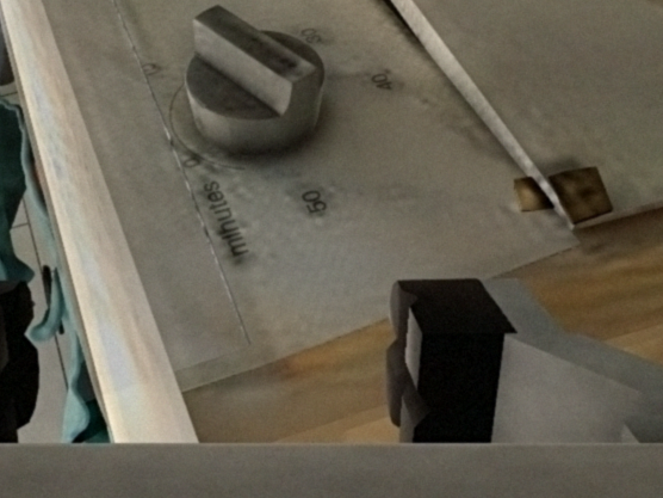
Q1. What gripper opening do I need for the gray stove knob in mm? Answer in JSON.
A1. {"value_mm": 39}

